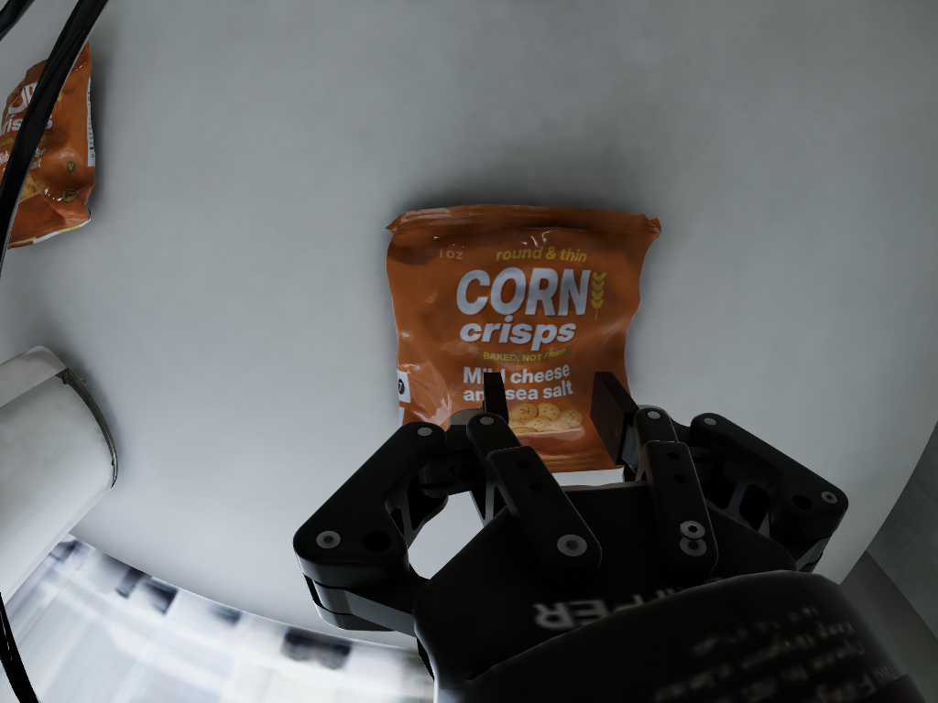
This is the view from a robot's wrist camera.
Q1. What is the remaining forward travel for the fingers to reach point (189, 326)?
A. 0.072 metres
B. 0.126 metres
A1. A.

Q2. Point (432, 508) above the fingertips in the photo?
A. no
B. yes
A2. A.

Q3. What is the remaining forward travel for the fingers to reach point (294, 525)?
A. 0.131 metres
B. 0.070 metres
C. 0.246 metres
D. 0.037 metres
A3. B.

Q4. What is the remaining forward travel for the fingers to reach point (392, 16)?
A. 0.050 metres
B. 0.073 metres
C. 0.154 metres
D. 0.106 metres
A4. B.

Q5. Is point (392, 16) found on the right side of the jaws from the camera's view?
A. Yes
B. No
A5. B.

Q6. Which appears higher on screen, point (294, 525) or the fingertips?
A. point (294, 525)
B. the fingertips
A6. B.

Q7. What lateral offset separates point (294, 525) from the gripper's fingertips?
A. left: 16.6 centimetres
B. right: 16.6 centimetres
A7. A.

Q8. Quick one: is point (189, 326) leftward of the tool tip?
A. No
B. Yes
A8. B.

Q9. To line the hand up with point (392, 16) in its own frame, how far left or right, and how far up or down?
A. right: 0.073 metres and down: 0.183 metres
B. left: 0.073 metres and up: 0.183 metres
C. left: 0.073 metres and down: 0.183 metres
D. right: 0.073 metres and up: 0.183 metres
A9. B.

